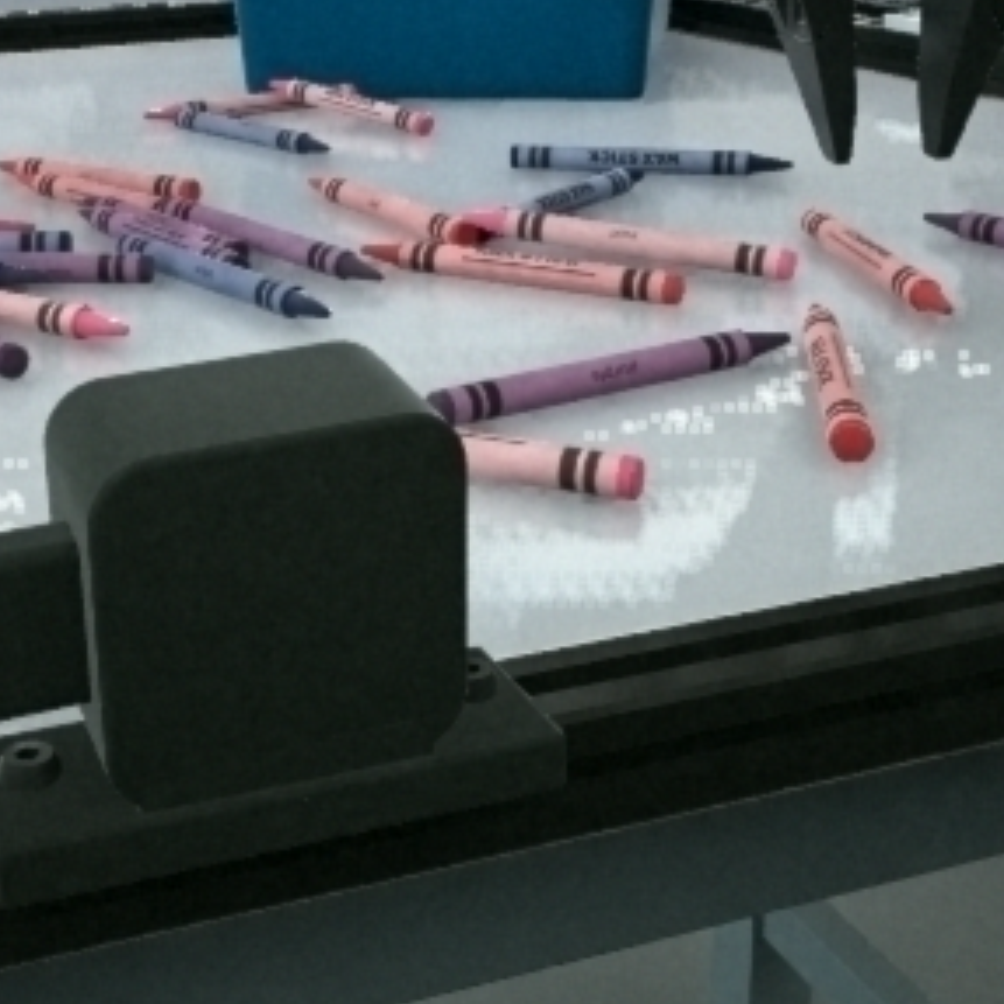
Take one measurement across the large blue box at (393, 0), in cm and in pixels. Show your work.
Actual size ≈ 19.4 cm
Edge pixels: (234, 0), (671, 0)
Apparent size = 671 - 234 = 437 px
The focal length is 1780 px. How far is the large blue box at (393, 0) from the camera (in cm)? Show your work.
Distance = focal length * actual size / apparent size = 1780 * 19.4 / 437 = 79.0 cm
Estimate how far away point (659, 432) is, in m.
0.35
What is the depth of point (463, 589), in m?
0.22
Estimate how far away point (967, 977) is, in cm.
137.2
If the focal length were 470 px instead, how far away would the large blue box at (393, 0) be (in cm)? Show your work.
Distance = focal length * actual size / apparent size = 470 * 19.4 / 437 = 20.9 cm
